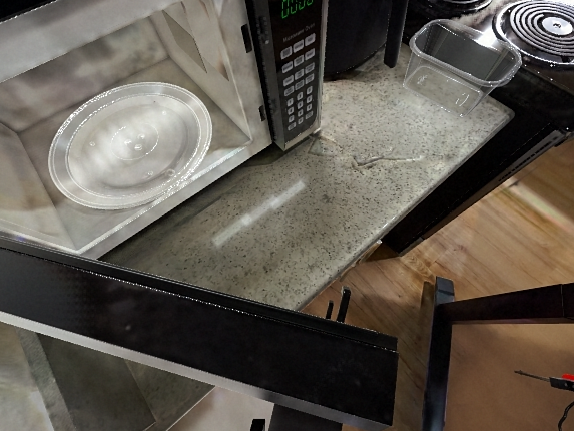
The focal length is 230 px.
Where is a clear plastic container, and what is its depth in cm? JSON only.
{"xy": [446, 48], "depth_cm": 49.9}
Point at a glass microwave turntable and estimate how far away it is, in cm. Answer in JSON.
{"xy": [158, 153], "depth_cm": 39.7}
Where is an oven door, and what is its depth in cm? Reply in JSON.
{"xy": [506, 169], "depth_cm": 57.8}
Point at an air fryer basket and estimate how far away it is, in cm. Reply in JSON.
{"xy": [352, 24], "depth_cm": 43.8}
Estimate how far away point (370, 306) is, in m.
1.191
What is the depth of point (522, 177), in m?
1.437
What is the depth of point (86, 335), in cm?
8.9
